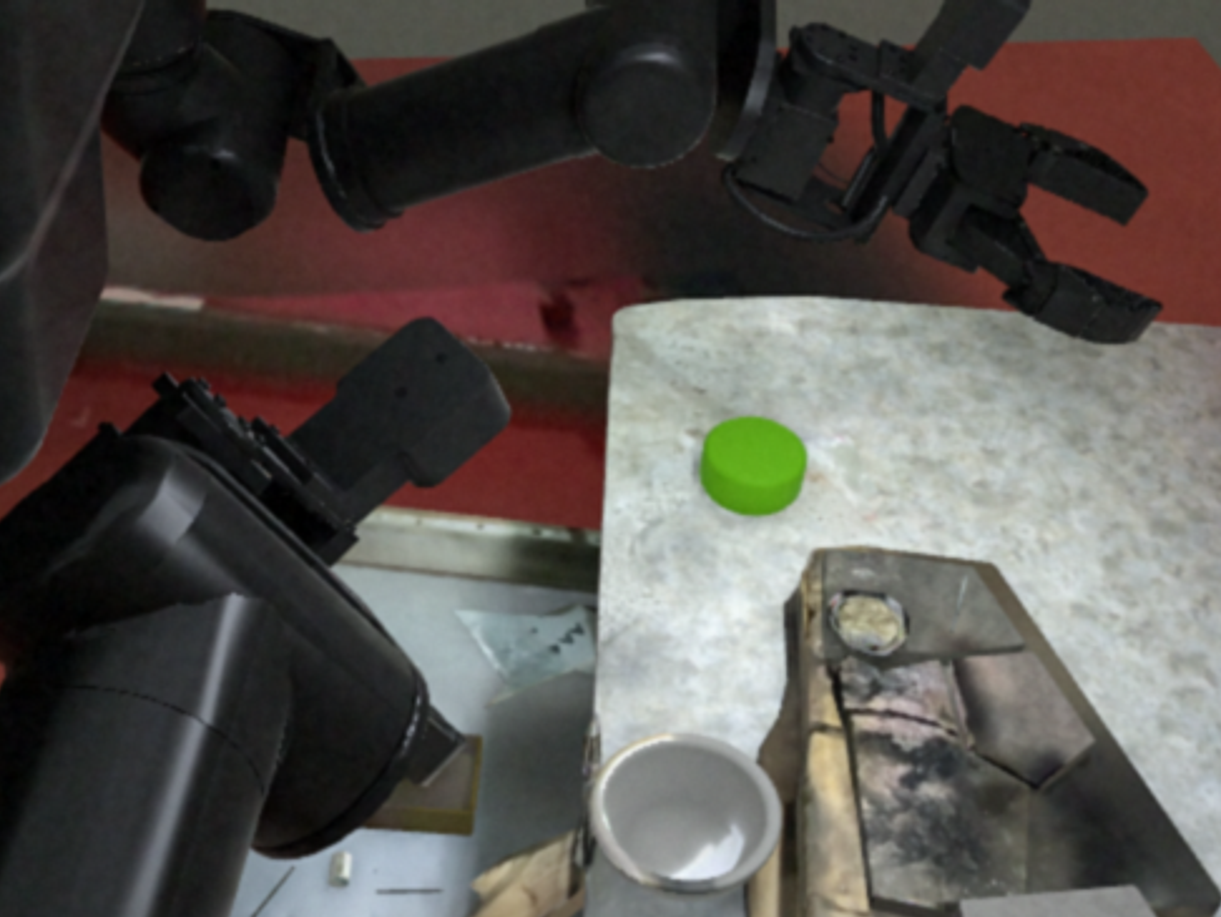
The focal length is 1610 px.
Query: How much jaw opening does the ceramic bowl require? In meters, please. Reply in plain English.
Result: 0.088 m wide.
